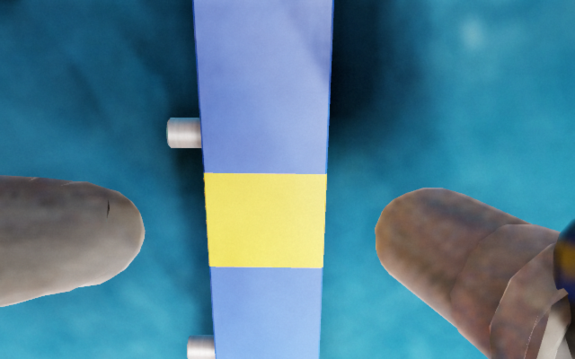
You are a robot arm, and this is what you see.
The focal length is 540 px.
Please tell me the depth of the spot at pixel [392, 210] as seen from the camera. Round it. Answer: 0.08 metres.
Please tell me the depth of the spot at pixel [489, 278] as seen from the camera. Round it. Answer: 0.06 metres.
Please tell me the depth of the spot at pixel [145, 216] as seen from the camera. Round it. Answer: 0.11 metres.
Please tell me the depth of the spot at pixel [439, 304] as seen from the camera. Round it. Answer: 0.07 metres.
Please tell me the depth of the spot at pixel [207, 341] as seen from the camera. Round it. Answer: 0.11 metres.
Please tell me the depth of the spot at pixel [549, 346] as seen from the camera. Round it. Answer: 0.05 metres.
